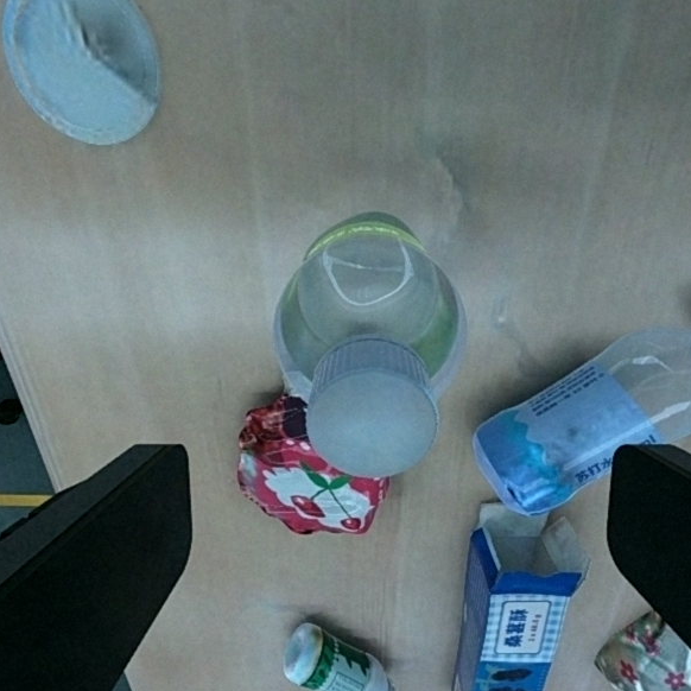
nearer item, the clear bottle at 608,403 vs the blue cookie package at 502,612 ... the clear bottle
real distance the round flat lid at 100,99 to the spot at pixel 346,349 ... 20.6 centimetres
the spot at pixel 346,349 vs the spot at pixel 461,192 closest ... the spot at pixel 346,349
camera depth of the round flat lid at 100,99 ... 20.2 centimetres
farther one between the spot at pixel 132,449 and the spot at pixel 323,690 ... the spot at pixel 323,690
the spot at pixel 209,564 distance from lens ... 34.4 centimetres
